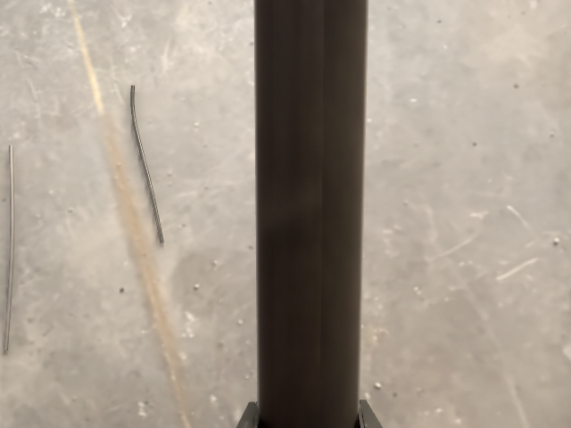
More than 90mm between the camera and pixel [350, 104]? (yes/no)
Yes

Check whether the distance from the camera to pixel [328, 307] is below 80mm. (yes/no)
No

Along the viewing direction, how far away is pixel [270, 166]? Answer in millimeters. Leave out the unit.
132

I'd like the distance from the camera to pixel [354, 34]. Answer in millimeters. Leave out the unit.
128

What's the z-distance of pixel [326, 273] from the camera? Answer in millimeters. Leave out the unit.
134

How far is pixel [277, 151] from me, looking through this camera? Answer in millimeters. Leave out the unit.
131

